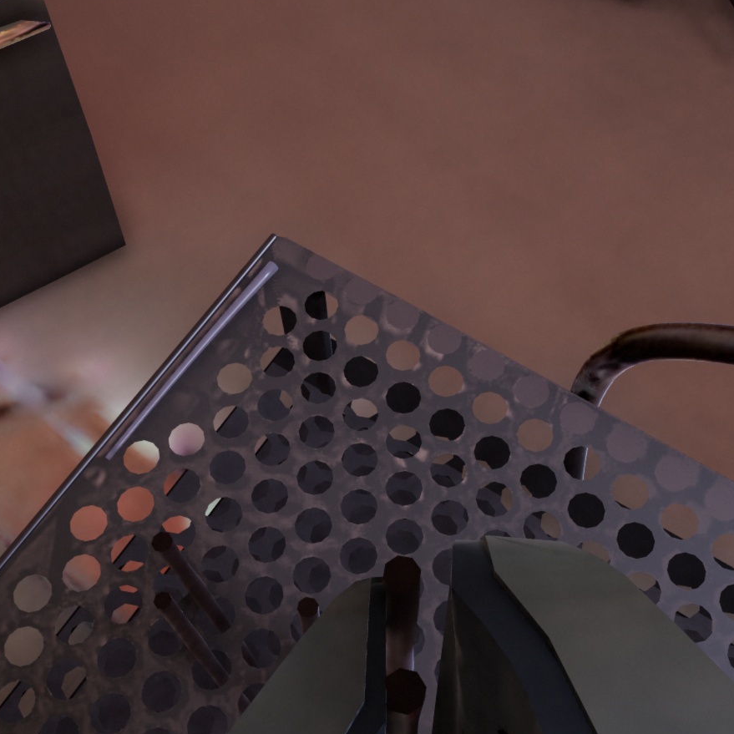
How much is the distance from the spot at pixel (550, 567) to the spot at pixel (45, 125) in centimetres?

It comes to 26.3 cm.

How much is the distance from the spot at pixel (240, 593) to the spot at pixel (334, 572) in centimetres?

It comes to 2.0 cm.

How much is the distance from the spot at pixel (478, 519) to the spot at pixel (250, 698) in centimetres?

It comes to 9.9 cm.

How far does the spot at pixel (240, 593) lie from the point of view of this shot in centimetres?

Looks like 21.5 cm.

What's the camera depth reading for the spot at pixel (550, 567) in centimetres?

Estimated at 7.2 cm.

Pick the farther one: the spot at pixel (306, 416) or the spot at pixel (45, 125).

the spot at pixel (45, 125)

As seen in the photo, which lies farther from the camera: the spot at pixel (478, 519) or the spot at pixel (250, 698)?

The spot at pixel (250, 698) is the farther one.

